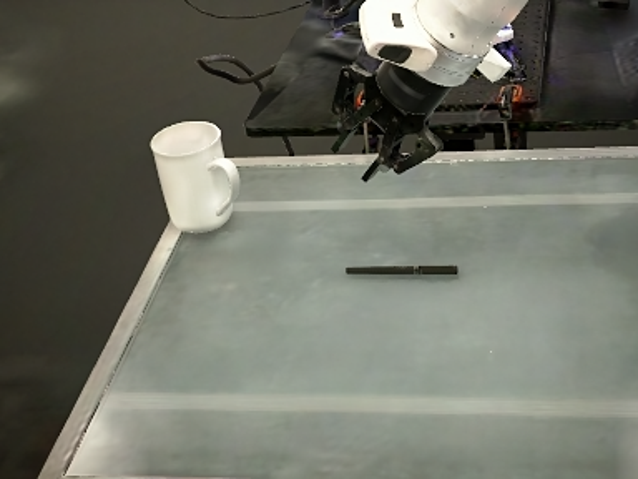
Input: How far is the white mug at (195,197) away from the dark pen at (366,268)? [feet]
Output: Approx. 0.8 feet.
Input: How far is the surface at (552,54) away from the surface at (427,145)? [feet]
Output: Approx. 2.3 feet.
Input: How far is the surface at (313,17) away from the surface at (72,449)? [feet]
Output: Approx. 3.8 feet.
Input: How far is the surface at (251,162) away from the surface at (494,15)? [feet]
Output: Approx. 2.0 feet.
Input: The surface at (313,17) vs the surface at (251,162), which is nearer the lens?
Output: The surface at (251,162).
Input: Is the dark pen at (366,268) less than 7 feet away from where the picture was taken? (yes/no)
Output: Yes.
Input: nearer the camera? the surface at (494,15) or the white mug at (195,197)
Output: The surface at (494,15).
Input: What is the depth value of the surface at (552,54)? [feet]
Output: Approx. 6.2 feet.
